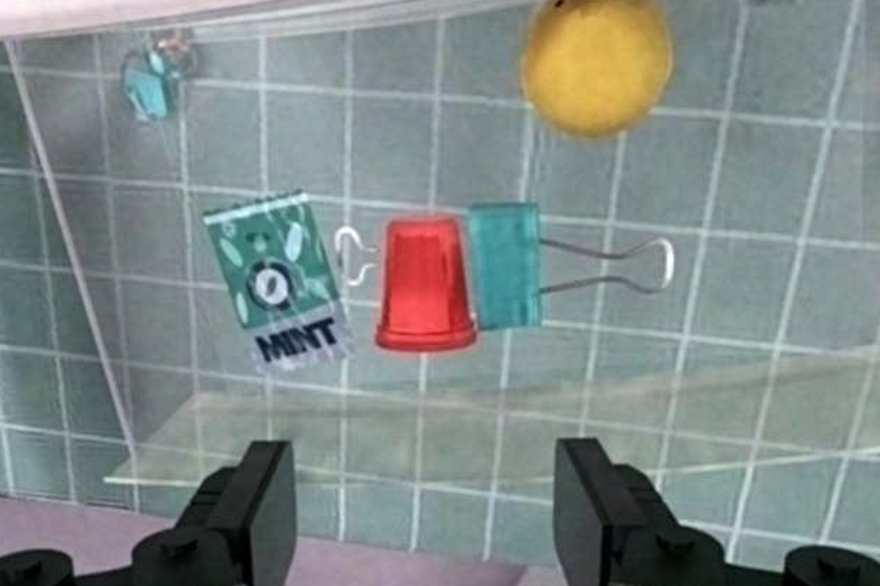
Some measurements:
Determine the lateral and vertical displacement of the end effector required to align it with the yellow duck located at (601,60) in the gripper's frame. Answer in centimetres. 3.9 cm right; 7.8 cm up
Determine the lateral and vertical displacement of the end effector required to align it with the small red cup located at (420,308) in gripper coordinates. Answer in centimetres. 0.1 cm left; 1.8 cm up
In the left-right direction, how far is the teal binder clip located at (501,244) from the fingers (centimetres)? 2.1 cm right
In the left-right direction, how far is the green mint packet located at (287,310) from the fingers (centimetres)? 4.0 cm left
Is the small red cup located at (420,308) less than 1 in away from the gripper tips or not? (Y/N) N
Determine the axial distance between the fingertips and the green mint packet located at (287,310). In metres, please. approx. 0.103 m
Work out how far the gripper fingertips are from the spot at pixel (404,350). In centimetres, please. approx. 7.7 cm
